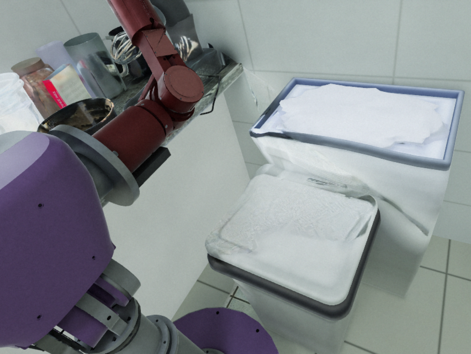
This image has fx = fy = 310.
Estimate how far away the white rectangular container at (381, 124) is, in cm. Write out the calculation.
Physical size ≈ 59.7 cm
Edge pixels: (266, 161), (444, 195)
Size in pixels = √((444 - 266)² + (195 - 161)²) = 181 px
Distance = focal length · physical size / size in pixels = 310 · 59.7 / 181 = 102.2 cm
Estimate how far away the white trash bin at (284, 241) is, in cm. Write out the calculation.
Physical size ≈ 47.2 cm
Edge pixels: (212, 230), (361, 280)
Size in pixels = √((361 - 212)² + (280 - 230)²) = 157 px
Distance = focal length · physical size / size in pixels = 310 · 47.2 / 157 = 93.2 cm
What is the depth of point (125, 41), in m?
1.36
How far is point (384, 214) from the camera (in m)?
1.07
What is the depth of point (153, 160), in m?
0.61
